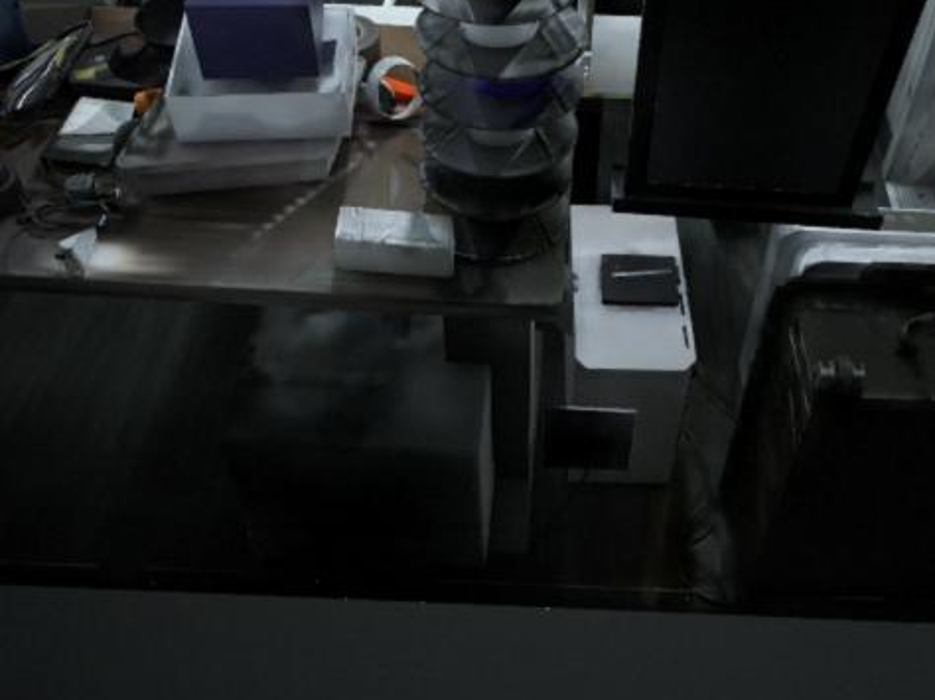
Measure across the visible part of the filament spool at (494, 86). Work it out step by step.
True span ≈ 20.1 cm
Edges: (424, 96), (581, 74)
Span in pixels = √((581 − 424)² + (96 − 74)²) = 159 px
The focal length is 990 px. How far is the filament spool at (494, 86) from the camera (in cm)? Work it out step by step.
Depth = focal length × true span ÷ span in pixels = 990 × 20.1 ÷ 159 = 125.2 cm
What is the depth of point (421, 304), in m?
1.261
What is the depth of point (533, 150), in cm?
125.4
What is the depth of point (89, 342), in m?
2.100
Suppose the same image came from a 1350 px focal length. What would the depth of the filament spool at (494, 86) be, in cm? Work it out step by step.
Depth = focal length × true span ÷ span in pixels = 1350 × 20.1 ÷ 159 = 170.7 cm
